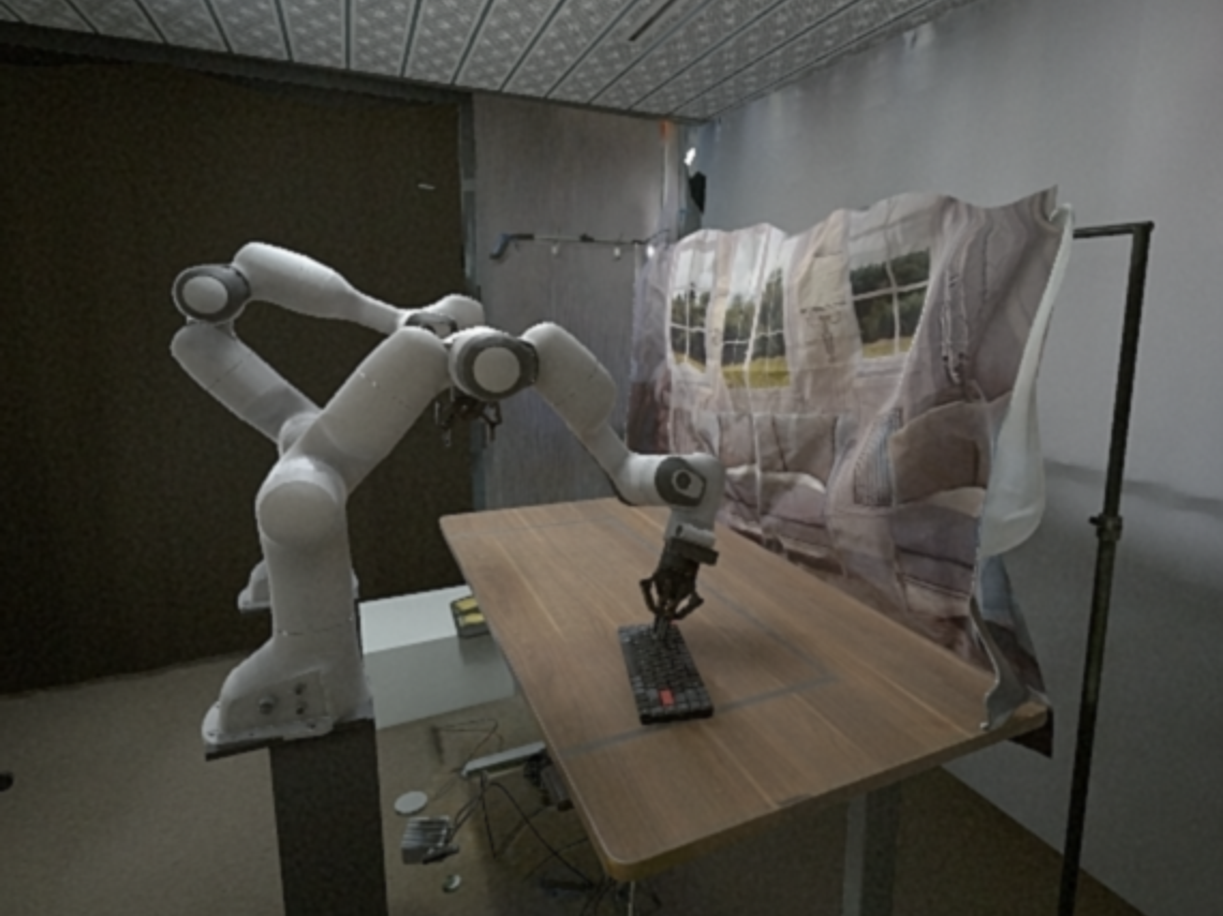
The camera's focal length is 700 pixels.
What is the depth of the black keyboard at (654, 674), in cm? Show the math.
True span ≈ 11.7 cm
Endpoints: (628, 681), (694, 665)
Span in pixels = sqrt((694 - 628)^2 + (681 - 665)^2) = 68 px
Distance = focal length * true span / span in pixels = 700 * 11.7 / 68 = 120.4 cm
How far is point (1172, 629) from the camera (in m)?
1.689
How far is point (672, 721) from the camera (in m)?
1.059
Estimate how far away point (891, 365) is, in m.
1.401
